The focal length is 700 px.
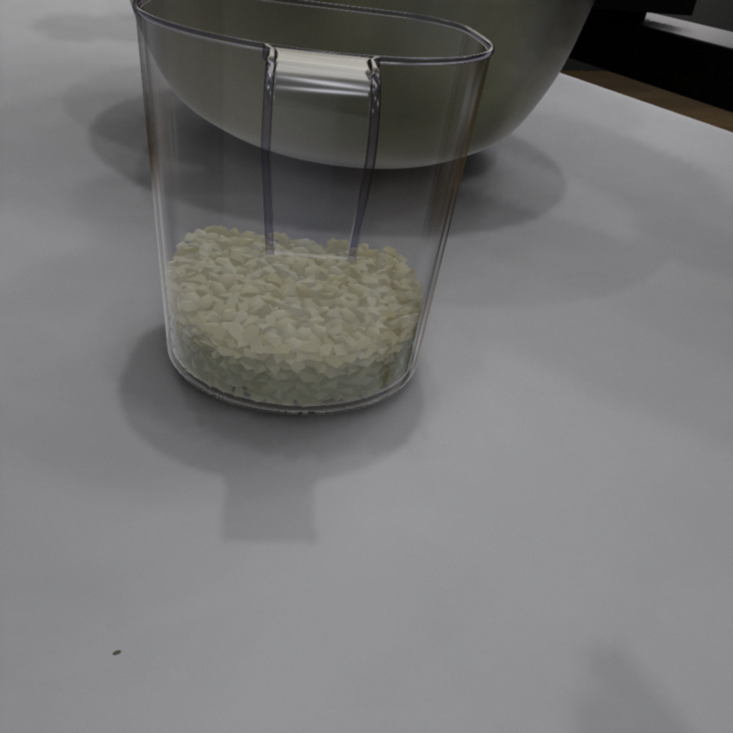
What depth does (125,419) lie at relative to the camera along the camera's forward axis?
152mm

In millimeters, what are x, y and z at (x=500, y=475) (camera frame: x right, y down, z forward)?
(29, 23, 151)

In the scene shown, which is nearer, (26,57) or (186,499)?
(186,499)

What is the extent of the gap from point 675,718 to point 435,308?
0.421 feet

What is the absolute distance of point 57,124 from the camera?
0.32 m

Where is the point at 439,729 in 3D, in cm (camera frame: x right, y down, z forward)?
(1.1, 5.3, 10.3)

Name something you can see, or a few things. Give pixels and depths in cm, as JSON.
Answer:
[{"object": "clear plastic container", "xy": [285, 190], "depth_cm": 10.6}]

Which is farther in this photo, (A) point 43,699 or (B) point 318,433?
(B) point 318,433

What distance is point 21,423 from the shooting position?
14.7cm

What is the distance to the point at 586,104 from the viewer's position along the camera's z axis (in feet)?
1.60

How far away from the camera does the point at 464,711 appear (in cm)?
10.6

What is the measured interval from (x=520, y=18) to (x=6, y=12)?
43.9cm

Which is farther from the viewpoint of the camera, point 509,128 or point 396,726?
point 509,128

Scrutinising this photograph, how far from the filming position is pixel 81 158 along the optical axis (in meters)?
0.28

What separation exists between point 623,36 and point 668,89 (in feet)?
0.27

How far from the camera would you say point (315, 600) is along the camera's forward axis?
0.12m

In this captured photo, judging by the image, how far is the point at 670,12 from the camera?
707mm

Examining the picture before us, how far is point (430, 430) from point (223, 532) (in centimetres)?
5.5
